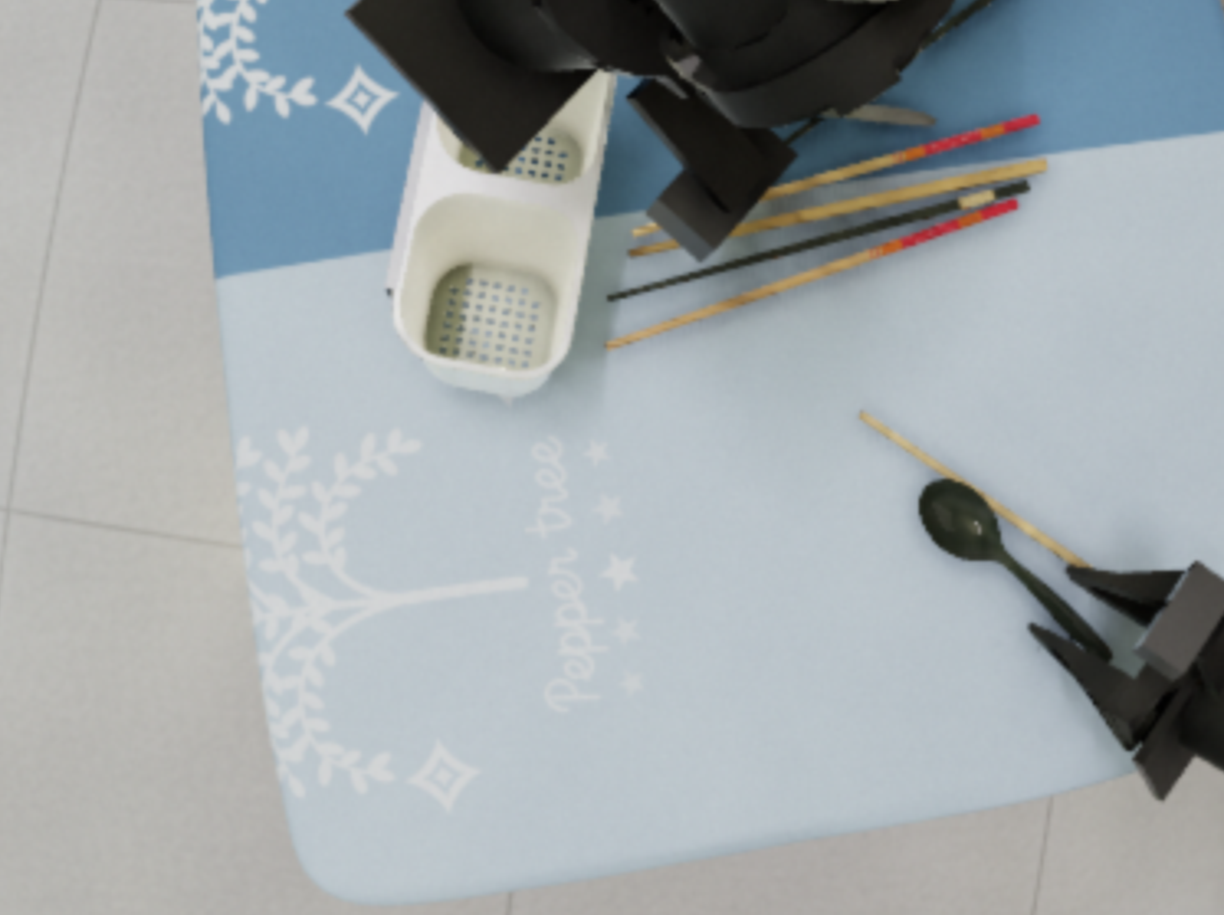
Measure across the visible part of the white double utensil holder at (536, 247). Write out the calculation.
Actual span ≈ 7.8 cm
Opposite edges: (400, 206), (589, 239)
Span in pixels = √((589 − 400)² + (239 − 206)²) = 192 px
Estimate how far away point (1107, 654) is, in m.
0.641
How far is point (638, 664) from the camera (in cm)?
63.5
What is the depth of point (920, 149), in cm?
67.6
